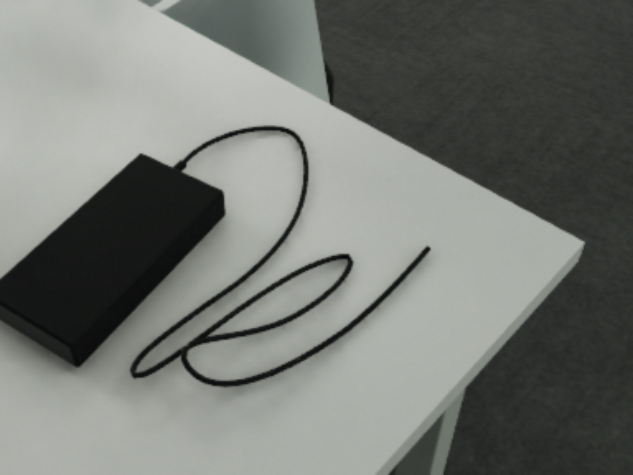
1. How long is the laptop charger near column 132, row 221 physically (cm)? Reply in plain English.
The longest measurement of the laptop charger near column 132, row 221 is around 19 cm.
2. Depth estimate for the laptop charger near column 132, row 221, please. Use cm. Reply in plain English.
Measured from the camera, the laptop charger near column 132, row 221 is 68 cm away.
